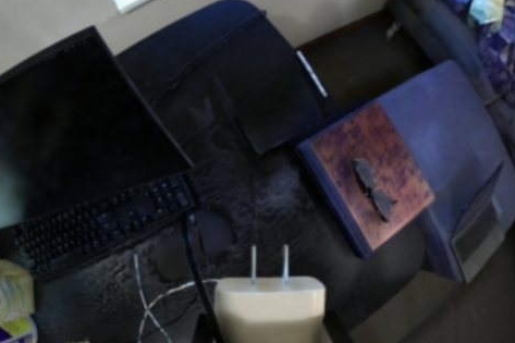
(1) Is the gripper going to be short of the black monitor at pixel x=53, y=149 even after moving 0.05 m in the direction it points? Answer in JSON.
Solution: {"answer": true}
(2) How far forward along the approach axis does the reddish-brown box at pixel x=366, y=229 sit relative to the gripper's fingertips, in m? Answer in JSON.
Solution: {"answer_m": 0.335}
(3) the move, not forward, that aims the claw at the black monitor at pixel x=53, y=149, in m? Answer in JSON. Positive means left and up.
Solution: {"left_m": 0.196, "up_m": 0.079}
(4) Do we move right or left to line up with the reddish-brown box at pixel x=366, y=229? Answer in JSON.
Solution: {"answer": "right"}
